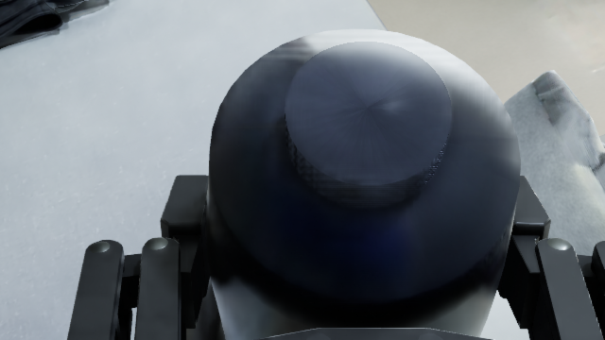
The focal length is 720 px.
[request] Where along the depth axis is the point at x=392, y=314, counting from the camera? Reply in plain English.
[reply] From where the picture was taken, the point at x=392, y=314 is about 11.2 centimetres away.
[request] Depth of the point at x=102, y=230 minus depth of the point at x=481, y=326? Reply in plain English.
[reply] Relative to the point at x=481, y=326, the point at x=102, y=230 is further back by 40.8 centimetres.
[request] Distance from the point at x=159, y=54 to the point at x=102, y=230? Reply in plain English.
[reply] Straight-line distance, the point at x=102, y=230 to the point at x=159, y=54: 18.3 centimetres.
[request] Depth estimate for the point at x=356, y=149, please. Reply in plain English.
[reply] In this image, the depth of the point at x=356, y=149 is roughly 10.8 centimetres.
[request] Which one's nearer, the point at x=413, y=4 or the point at x=159, y=54? Reply in plain English.
[reply] Of the point at x=413, y=4 and the point at x=159, y=54, the shallower in depth is the point at x=159, y=54.
[request] Need depth of the point at x=149, y=178 from the camera. Reply in plain English.
[reply] The point at x=149, y=178 has a depth from the camera of 57.9 centimetres.
